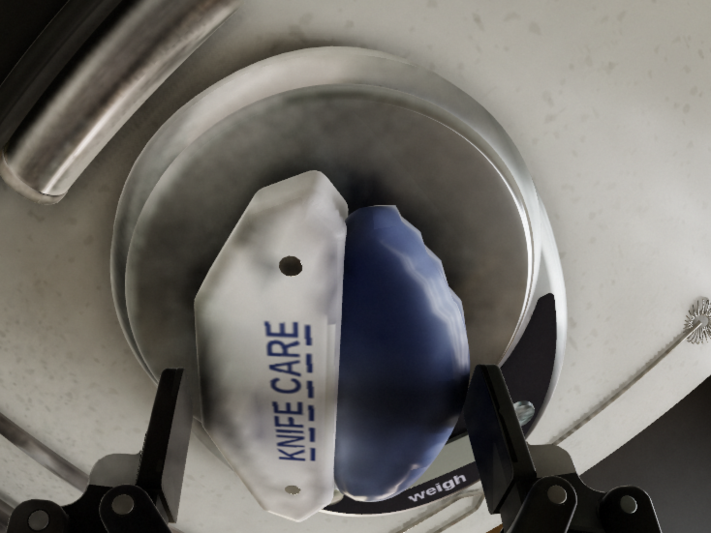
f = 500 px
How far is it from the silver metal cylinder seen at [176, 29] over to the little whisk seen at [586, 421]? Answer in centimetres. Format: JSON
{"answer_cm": 24.8}
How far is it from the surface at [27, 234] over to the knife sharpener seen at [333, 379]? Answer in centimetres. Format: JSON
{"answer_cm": 13.3}
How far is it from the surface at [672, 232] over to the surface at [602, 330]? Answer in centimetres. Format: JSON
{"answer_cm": 5.5}
